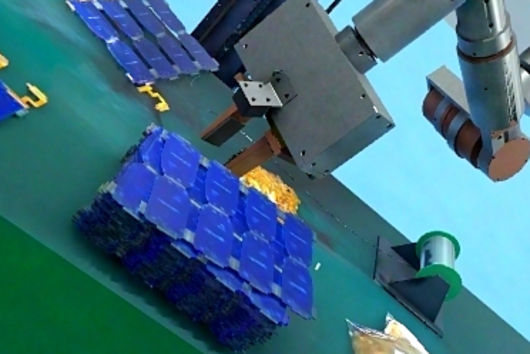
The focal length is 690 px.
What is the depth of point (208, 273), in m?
0.510
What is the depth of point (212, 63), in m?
0.809
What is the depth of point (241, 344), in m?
0.540
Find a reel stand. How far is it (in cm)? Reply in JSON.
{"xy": [438, 250], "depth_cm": 79.5}
